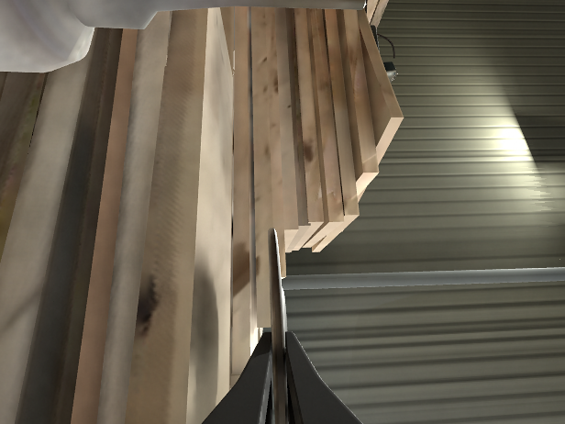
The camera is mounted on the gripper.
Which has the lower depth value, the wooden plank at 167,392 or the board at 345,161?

the wooden plank

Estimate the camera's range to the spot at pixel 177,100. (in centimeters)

14 cm

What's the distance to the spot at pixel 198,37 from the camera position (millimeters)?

160 mm

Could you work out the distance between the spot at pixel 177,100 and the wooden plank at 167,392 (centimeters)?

14 cm

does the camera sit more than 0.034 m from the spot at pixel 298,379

yes

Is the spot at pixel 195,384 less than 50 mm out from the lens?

no

